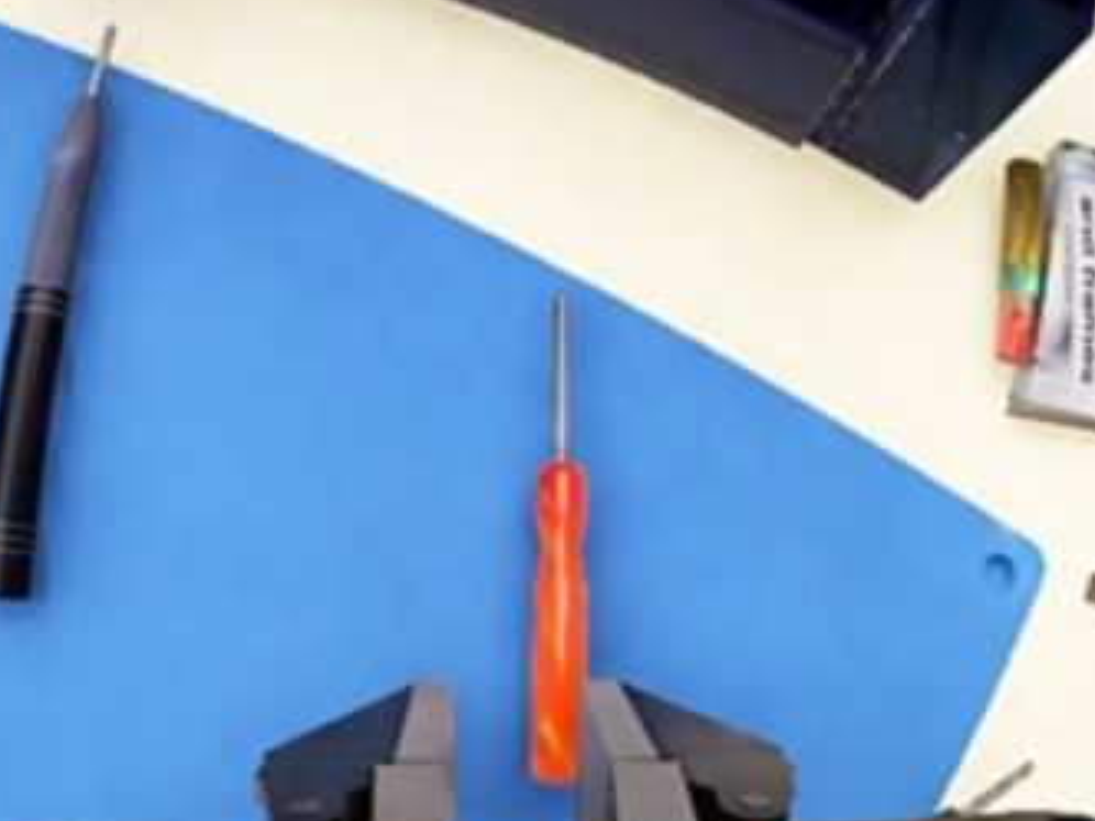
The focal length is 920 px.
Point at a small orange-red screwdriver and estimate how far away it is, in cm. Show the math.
Position in the image: (559, 684)
Edges: (559, 294), (559, 783)
Span in the image = 783 - 294 = 489 px
Real span ≈ 9.2 cm
Distance = focal length * real span / span in the image = 920 * 9.2 / 489 = 17.3 cm
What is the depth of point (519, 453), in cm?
17.6
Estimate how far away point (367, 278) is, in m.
0.180
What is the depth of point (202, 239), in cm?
18.2
